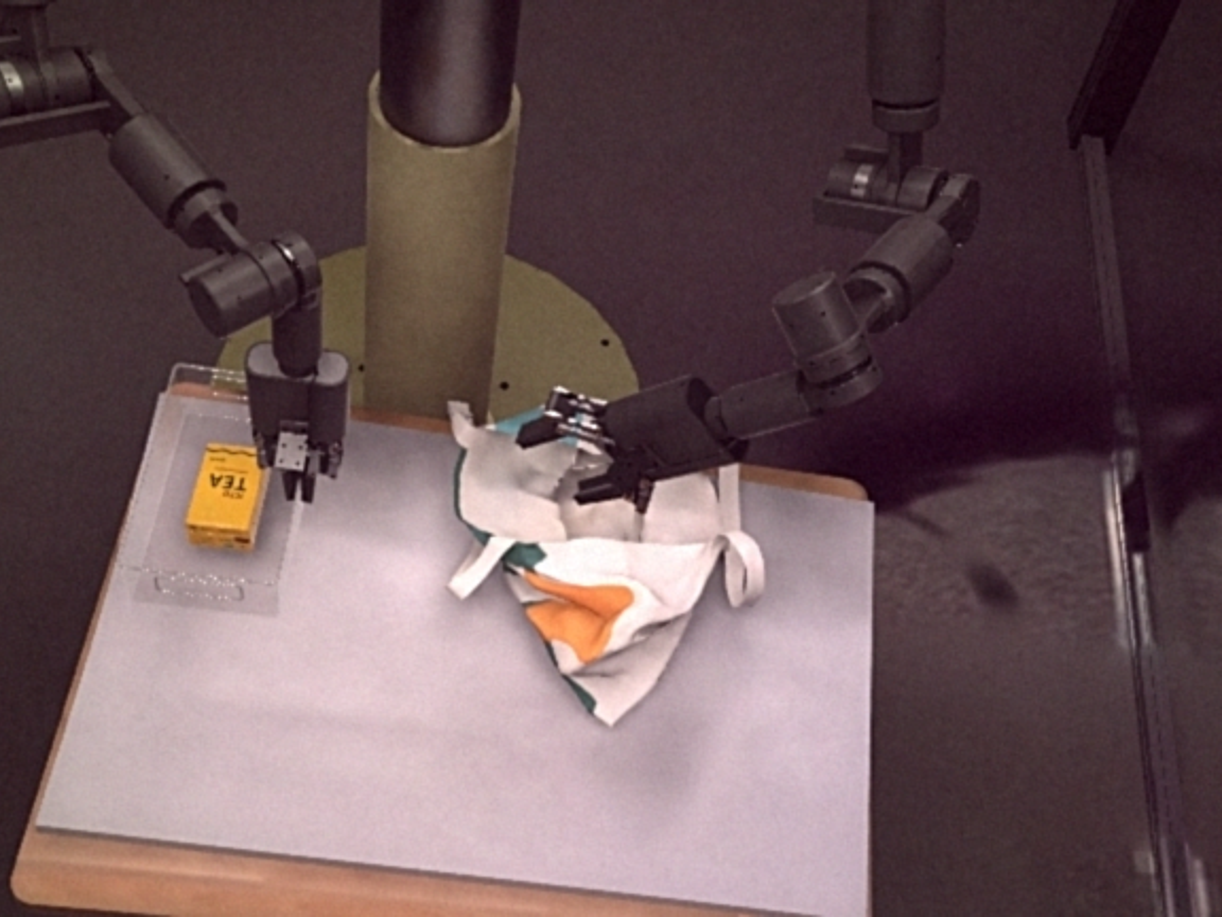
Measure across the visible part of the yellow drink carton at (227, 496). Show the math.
Physical span ≈ 11.2 cm
Edges: (216, 547), (240, 445)
Apparent span = √((240 − 216)² + (547 − 445)²) = 105 px
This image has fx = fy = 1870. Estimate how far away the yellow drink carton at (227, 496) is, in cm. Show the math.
Distance = focal length × physical span ÷ apparent span = 1870 × 11.2 ÷ 105 = 199.5 cm
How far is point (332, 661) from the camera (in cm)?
188.2
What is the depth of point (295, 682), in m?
1.862
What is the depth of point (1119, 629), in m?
2.855
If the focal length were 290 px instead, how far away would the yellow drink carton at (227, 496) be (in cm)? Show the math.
Distance = focal length × physical span ÷ apparent span = 290 × 11.2 ÷ 105 = 30.9 cm
